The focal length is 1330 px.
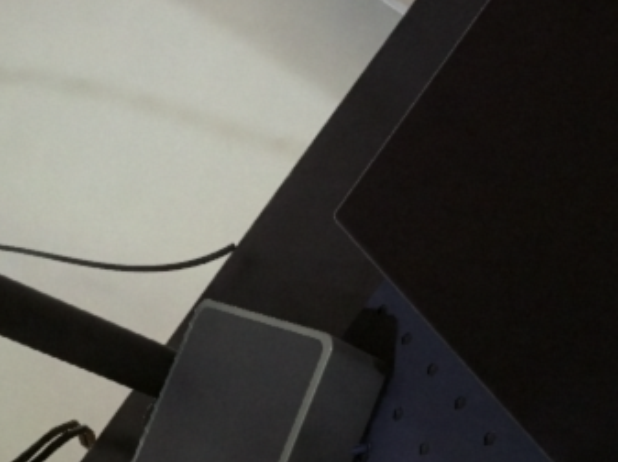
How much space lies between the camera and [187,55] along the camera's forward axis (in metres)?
1.436

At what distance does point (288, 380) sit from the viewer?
0.596 meters

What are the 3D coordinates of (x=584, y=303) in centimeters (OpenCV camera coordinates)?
(8.9, 2.3, 43.8)

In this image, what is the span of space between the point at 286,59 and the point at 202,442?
0.908 meters

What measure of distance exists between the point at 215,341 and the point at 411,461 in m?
0.125

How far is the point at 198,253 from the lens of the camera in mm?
1574

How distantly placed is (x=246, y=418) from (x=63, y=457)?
1.100m

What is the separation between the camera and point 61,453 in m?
1.649

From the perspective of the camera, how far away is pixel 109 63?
1405mm

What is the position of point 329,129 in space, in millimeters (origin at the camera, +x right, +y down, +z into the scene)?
(11, -57, 747)

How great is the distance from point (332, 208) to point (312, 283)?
0.043 meters

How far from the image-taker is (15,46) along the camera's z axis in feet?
4.448

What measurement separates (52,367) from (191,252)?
21.8cm

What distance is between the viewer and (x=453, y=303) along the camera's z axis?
483 mm

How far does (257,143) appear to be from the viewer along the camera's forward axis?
5.008ft

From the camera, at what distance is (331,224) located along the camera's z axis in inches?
27.94

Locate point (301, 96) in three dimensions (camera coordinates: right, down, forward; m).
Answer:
(-0.009, -0.154, 1.516)
